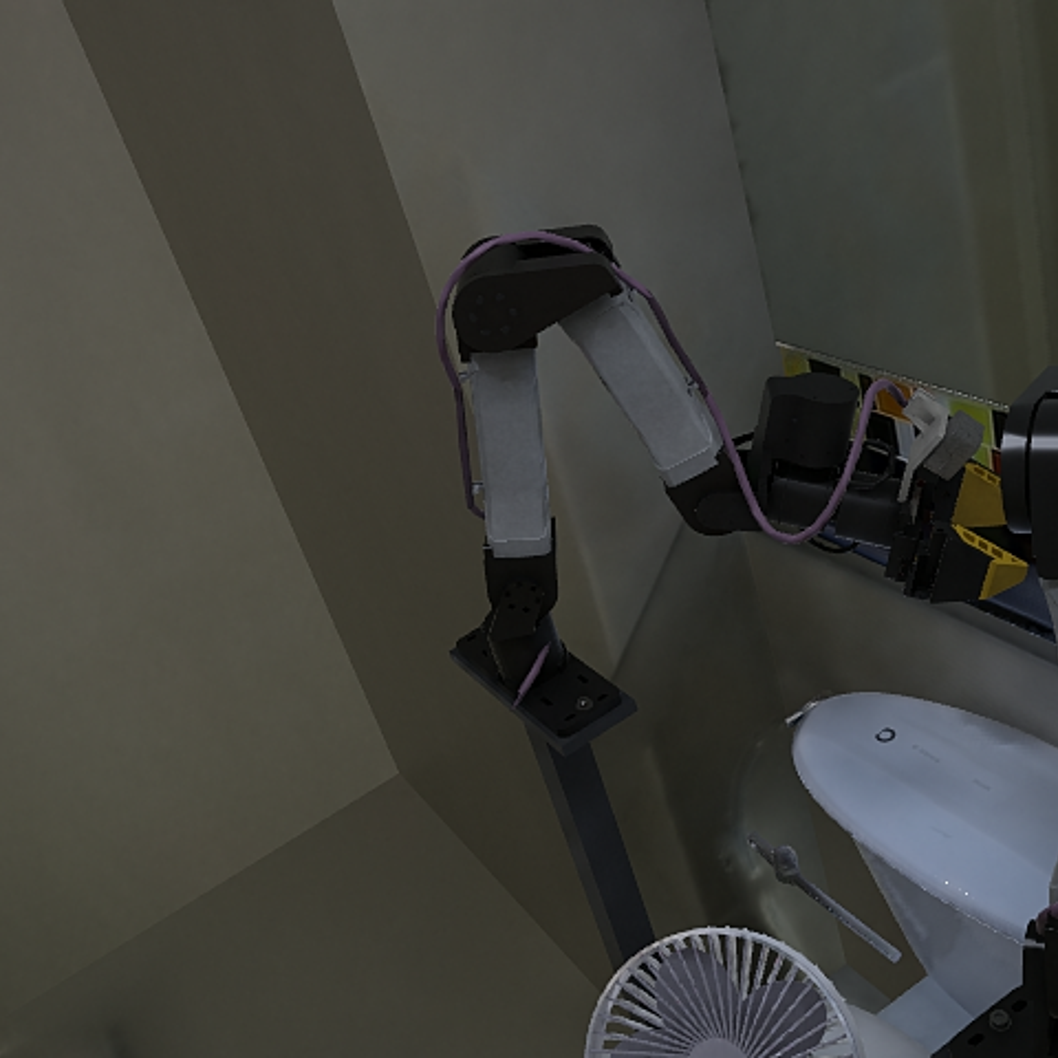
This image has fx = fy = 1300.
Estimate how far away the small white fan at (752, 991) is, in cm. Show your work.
Real span ≈ 18.7 cm
Endpoints: (604, 991), (837, 991)
Apparent span = 837 - 604 = 233 px
Depth = focal length × real span / apparent span = 1300 × 18.7 / 233 = 104.3 cm
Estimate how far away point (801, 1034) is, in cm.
102.3
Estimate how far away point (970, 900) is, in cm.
106.9
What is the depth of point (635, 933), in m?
1.367
